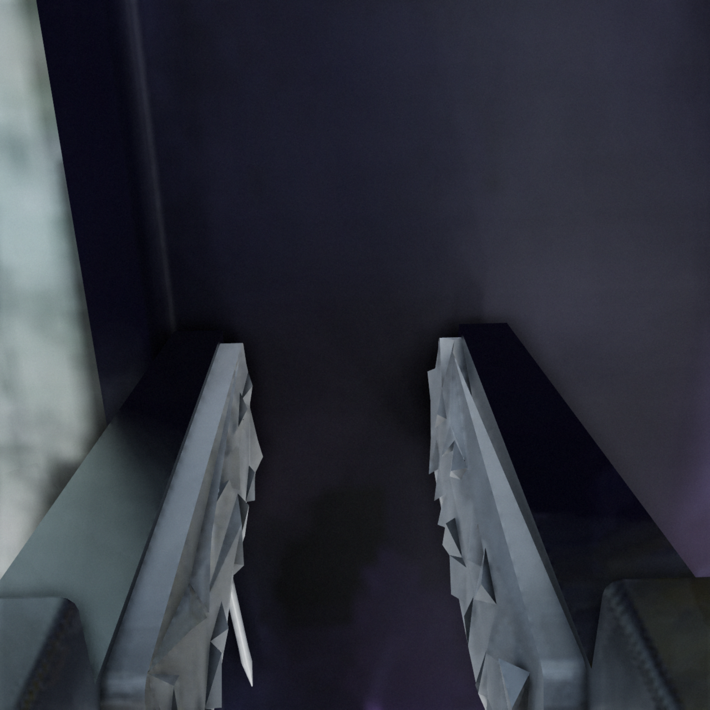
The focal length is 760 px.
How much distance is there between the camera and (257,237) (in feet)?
0.23

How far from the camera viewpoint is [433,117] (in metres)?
0.07

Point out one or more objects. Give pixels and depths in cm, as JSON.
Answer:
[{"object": "silver needle", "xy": [233, 610], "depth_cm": 8.0}]

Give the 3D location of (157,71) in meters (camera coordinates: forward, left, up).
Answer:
(0.063, 0.016, 0.024)

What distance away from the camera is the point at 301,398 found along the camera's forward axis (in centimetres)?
7.5

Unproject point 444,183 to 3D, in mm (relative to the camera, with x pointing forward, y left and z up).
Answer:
(68, -8, 15)

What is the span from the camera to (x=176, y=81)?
0.06m

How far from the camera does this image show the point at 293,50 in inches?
2.49

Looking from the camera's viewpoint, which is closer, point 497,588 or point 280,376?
point 497,588

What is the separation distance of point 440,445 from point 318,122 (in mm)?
30

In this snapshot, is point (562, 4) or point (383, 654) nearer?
point (562, 4)

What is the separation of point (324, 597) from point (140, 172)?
49 millimetres

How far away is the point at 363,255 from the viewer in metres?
0.07

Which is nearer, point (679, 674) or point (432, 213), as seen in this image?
point (679, 674)

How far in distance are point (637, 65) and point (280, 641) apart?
0.07 m

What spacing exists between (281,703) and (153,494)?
0.178 ft

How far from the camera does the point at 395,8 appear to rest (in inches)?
2.47

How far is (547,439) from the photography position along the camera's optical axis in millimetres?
51
